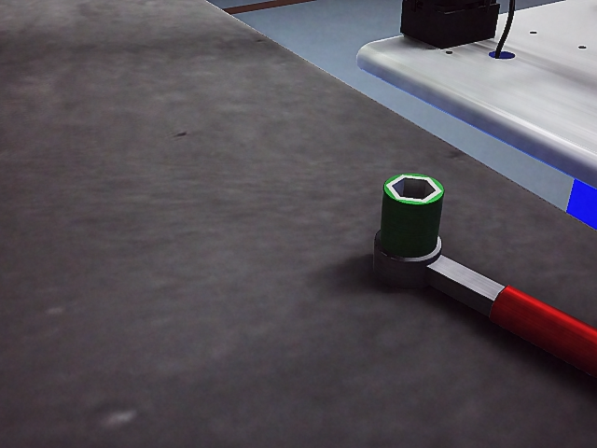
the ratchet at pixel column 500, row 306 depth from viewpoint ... 19 cm
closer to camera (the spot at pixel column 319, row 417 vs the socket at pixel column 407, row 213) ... the spot at pixel column 319, row 417
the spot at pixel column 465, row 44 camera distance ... 45 cm
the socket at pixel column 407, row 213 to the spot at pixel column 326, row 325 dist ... 5 cm
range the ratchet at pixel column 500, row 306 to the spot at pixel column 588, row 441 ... 5 cm
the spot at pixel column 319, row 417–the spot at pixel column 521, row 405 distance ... 6 cm
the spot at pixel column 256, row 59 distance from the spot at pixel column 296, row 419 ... 33 cm
